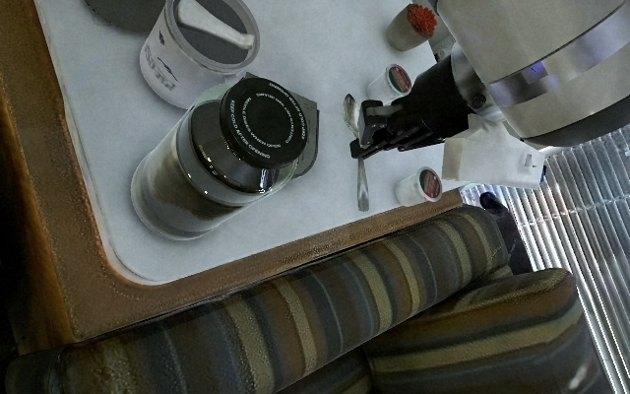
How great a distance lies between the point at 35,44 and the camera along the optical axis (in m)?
0.465

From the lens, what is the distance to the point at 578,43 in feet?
0.875

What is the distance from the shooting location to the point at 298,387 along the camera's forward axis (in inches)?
29.17

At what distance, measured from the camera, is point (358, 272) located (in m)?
0.641

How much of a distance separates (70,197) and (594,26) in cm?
43.8

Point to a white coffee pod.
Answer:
(412, 194)

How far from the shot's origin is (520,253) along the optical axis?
1.161 meters

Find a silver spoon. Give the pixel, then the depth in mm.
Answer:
(360, 180), 565 mm

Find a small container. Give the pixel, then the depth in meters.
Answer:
(408, 33), 0.713 meters

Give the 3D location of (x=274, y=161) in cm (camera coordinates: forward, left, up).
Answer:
(31.6, 2.8, 2.4)

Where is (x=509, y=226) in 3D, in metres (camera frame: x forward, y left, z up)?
(1.174, -0.489, -0.073)

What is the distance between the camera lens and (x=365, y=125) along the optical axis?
475mm

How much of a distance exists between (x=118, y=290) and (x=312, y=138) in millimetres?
266

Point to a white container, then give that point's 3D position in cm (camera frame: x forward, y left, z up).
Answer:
[161, 64], at (43.2, 14.2, 12.3)

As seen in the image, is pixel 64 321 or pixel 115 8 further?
pixel 115 8

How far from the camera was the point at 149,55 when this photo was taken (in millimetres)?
445

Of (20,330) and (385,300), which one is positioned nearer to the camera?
(385,300)

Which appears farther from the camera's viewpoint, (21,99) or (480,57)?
(21,99)

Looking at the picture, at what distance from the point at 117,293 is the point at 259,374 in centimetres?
17.6

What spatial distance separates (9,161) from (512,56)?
20.47 inches

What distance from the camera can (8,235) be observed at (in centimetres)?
63.6
